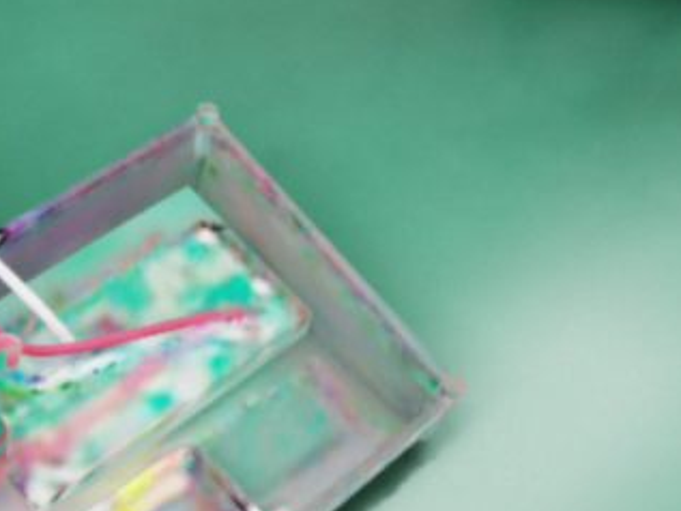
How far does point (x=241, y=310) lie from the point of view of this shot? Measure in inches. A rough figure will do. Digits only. 10
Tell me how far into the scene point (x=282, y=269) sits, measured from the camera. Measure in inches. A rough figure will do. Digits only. 10
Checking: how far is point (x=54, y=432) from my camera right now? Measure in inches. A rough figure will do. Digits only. 9
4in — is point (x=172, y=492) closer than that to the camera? No.
